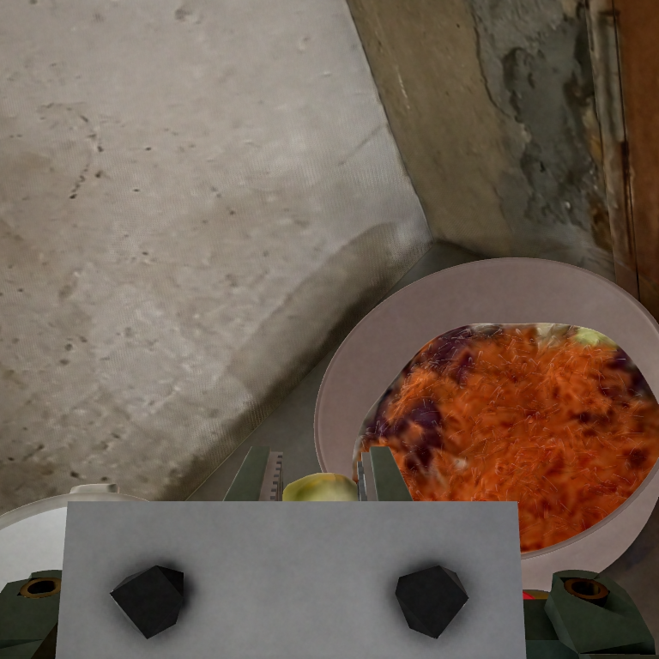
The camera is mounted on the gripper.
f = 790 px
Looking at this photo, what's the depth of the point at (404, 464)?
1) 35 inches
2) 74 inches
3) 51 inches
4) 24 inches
4)
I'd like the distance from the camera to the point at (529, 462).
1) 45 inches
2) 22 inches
2)
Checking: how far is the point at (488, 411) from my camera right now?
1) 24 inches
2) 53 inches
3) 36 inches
1)
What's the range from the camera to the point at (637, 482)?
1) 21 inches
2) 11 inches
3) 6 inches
1)
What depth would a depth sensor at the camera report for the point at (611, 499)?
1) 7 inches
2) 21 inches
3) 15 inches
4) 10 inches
2)
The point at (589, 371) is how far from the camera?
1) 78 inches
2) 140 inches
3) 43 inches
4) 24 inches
4)
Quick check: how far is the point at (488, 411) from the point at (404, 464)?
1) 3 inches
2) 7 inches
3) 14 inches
1)
